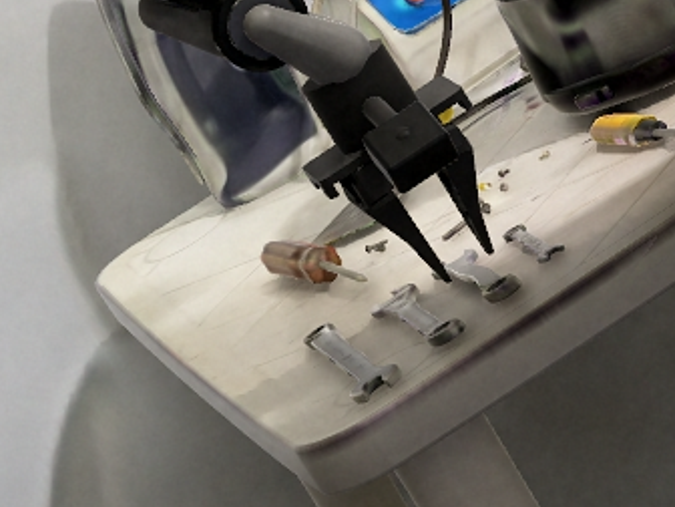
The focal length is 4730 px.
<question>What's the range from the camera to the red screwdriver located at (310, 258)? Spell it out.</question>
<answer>three hundred seven centimetres</answer>
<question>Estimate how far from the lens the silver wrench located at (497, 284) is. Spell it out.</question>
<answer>two hundred seventy-nine centimetres</answer>
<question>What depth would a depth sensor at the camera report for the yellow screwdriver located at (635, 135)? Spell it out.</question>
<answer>two hundred ninety-three centimetres</answer>
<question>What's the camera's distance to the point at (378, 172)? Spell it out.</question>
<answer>two hundred eighty centimetres</answer>
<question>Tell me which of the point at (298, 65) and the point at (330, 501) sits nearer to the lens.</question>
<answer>the point at (298, 65)</answer>
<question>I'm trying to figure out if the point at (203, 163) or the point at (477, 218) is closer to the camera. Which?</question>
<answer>the point at (477, 218)</answer>
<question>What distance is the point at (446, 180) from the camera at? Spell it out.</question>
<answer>two hundred eighty-six centimetres</answer>
